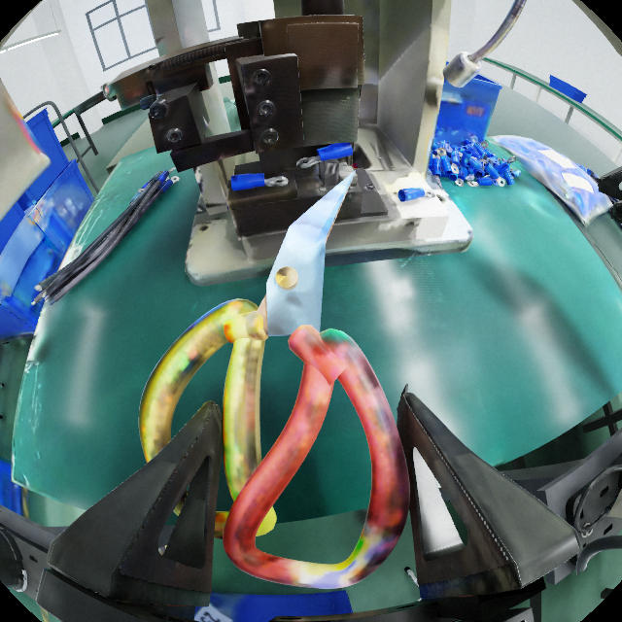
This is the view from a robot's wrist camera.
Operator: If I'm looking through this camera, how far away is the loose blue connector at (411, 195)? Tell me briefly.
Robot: Roughly 228 millimeters.
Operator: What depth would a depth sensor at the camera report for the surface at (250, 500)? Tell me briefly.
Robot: 79 millimeters, roughly.
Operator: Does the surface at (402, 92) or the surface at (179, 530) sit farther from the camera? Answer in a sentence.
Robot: It would be the surface at (402, 92).
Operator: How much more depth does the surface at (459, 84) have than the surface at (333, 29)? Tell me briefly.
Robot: By about 55 millimeters.
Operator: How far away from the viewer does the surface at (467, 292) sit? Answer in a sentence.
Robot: The depth is 237 millimeters.
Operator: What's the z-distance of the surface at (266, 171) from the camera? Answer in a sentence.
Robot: The surface at (266, 171) sits about 210 millimeters away.
